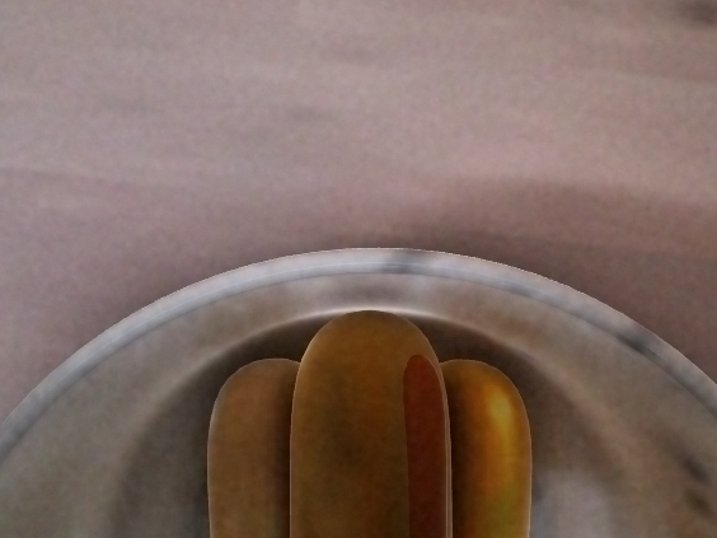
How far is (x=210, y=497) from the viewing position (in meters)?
0.100

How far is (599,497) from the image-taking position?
0.112 meters

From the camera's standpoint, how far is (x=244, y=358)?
4.32 inches

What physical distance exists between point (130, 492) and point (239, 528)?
0.084 ft

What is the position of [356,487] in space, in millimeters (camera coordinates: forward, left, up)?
(79, 0, -27)

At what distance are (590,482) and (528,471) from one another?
1.9 cm

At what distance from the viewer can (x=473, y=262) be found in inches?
2.83

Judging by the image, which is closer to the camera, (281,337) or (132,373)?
(132,373)

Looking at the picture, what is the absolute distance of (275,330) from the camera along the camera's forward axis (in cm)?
10.6

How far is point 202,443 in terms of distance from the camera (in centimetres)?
11.4

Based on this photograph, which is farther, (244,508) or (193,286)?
(244,508)

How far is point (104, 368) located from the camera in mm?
76

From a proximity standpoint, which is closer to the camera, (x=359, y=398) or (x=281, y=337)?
(x=359, y=398)

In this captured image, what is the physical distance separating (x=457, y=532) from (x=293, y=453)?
0.029 metres

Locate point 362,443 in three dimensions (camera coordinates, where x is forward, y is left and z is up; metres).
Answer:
(0.079, -0.001, -0.021)

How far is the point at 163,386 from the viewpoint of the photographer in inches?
3.82

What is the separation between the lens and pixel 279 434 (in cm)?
9.5

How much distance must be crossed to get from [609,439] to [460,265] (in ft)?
0.169

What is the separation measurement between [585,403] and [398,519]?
4.0 cm

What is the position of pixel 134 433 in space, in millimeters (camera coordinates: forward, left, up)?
(103, 36, -26)
